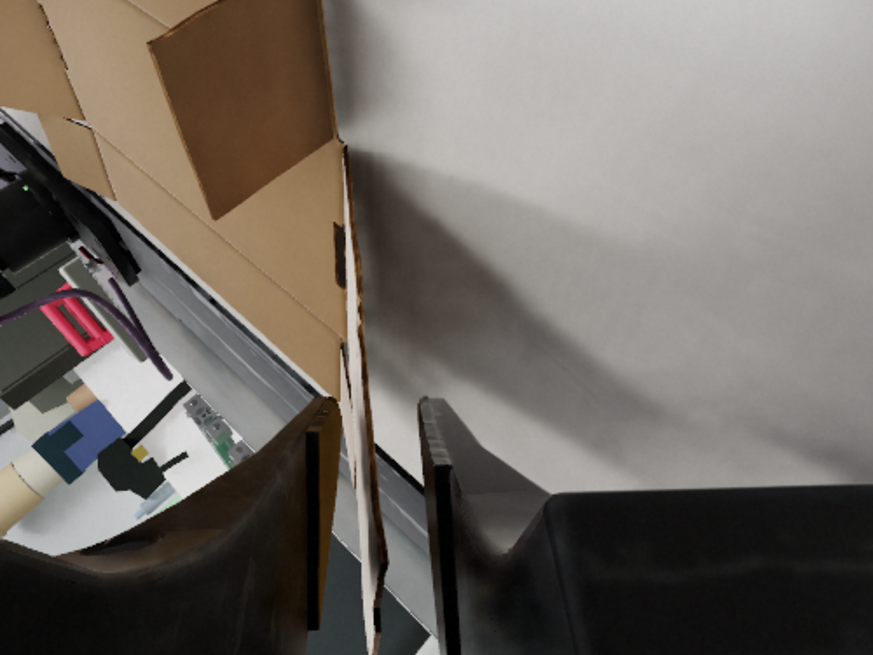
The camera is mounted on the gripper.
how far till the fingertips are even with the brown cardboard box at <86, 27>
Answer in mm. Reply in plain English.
To be level with the brown cardboard box at <86, 27>, the gripper must still advance 154 millimetres.
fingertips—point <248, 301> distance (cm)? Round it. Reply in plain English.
The separation between the fingertips and point <248, 301> measures 15 centimetres.
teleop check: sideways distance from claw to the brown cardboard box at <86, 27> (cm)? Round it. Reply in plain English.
The arm's lateral step to align the jaws with the brown cardboard box at <86, 27> is 11 centimetres left.
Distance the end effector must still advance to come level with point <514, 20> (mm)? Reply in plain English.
The forward offset of point <514, 20> from the gripper's fingertips along the approach axis is 18 millimetres.
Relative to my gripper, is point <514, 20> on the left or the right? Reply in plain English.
To grasp point <514, 20>, the jaws have to slide right.
